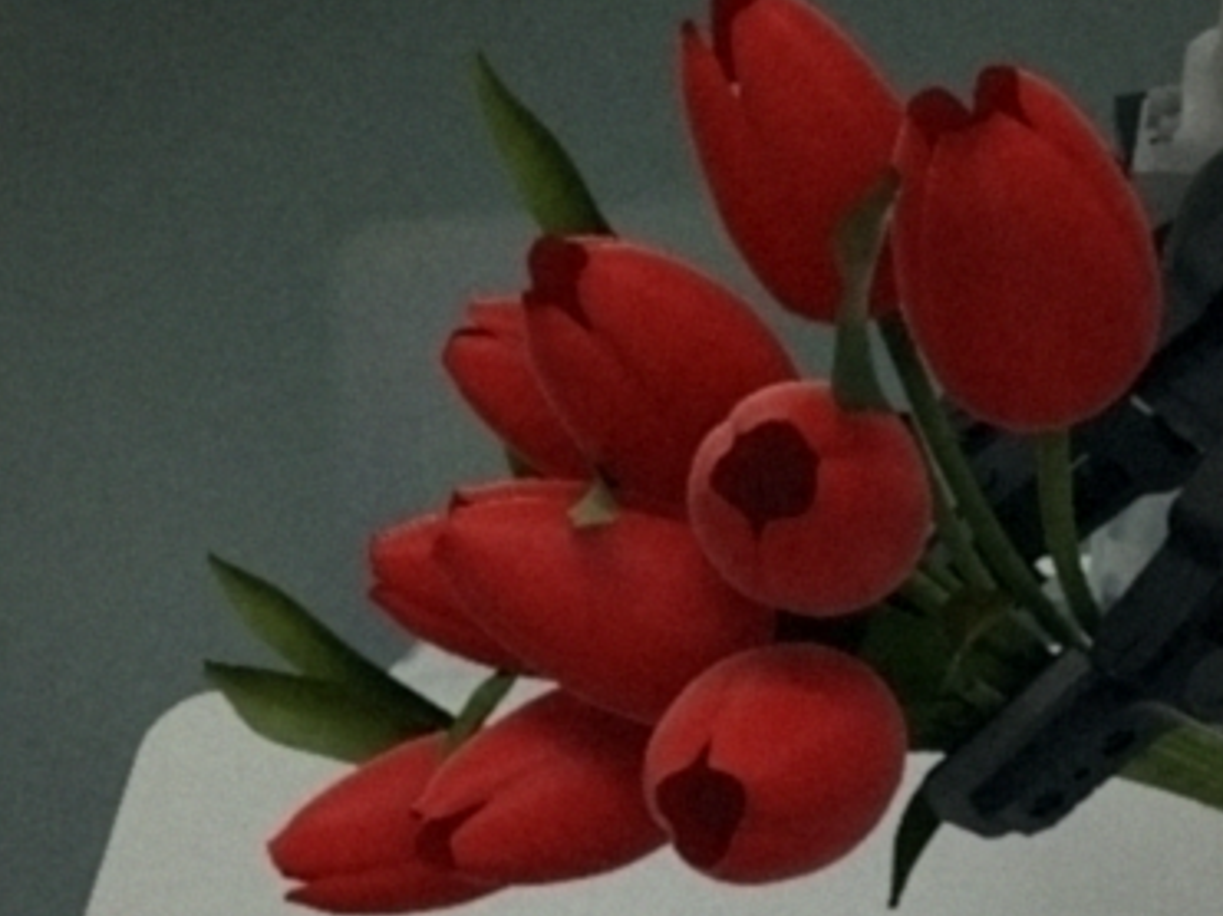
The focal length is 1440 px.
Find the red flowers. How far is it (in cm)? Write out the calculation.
Pixel: (667, 502)
Edges: (493, 895), (920, 89)
Span in the image = sqrt((920 - 493)^2 + (895 - 89)^2) = 912 px
Real span: about 13.1 cm
Distance = focal length * real span / span in the image = 1440 * 13.1 / 912 = 20.7 cm
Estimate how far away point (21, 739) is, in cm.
186.5
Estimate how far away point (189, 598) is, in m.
1.94
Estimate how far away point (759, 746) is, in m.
0.18
